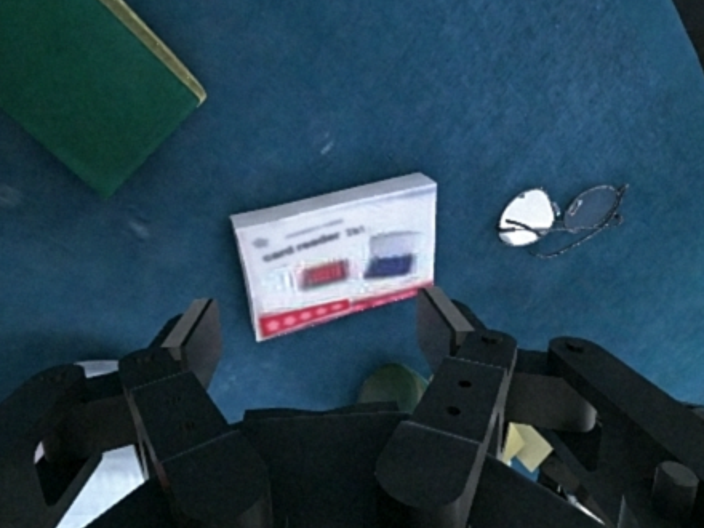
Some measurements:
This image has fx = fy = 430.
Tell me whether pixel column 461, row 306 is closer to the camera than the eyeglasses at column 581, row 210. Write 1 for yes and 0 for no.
1

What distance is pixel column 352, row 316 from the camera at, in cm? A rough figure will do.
34 cm

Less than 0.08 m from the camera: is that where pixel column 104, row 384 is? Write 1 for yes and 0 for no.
0

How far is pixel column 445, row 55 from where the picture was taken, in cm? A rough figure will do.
27 cm

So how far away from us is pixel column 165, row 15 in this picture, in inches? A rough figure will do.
8 in

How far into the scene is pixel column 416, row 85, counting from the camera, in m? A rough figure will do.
0.27 m

